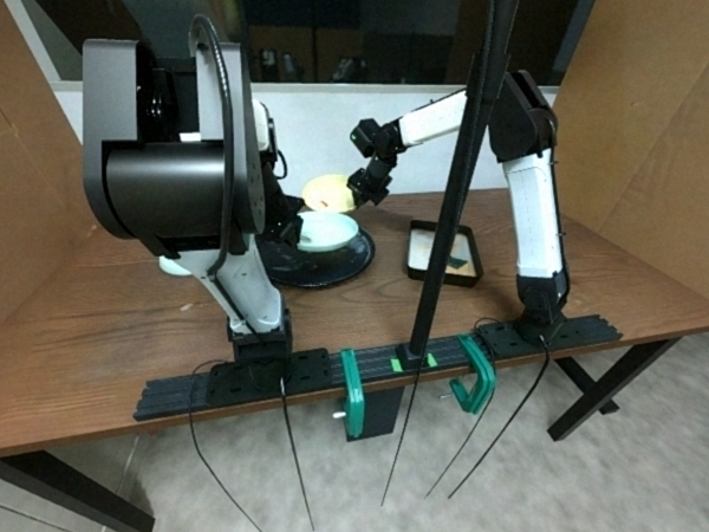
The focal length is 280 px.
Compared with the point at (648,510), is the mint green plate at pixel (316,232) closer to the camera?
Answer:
yes
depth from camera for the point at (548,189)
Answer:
43.7 cm
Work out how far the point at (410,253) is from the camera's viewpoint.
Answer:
79.3 cm
